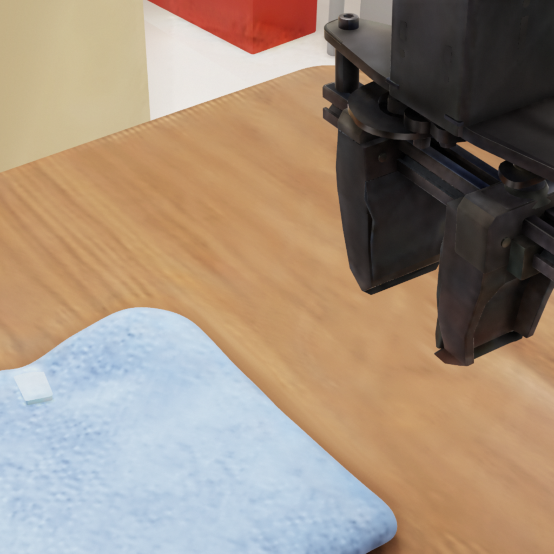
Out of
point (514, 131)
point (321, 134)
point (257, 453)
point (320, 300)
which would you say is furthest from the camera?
point (321, 134)

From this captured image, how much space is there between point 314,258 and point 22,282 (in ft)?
0.436

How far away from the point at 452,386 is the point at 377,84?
0.190 meters

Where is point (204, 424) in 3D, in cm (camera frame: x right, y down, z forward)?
(-2.7, 5.4, 39.0)

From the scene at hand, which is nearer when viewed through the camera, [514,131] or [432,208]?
[514,131]

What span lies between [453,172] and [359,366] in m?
0.195

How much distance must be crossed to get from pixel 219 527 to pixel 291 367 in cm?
10.0

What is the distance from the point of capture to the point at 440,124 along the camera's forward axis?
0.239 metres

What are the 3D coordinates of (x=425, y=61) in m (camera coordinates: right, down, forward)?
(0.033, -0.048, 0.236)

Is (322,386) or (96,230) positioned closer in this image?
(322,386)

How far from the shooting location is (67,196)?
1.751 feet

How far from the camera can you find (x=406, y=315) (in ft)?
1.522

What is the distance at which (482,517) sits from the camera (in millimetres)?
375

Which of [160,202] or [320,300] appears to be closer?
[320,300]

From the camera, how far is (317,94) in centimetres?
62.6

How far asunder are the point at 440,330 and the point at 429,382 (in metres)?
0.168

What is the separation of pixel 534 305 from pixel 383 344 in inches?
7.31

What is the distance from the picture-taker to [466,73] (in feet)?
0.744

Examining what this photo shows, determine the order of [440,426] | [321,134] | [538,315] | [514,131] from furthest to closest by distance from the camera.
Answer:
[321,134]
[440,426]
[538,315]
[514,131]

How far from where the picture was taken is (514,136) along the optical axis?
9.04 inches

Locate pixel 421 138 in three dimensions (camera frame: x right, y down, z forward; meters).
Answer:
(0.034, -0.032, 0.250)

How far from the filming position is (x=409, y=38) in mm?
238

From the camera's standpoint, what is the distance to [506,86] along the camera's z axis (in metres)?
0.234
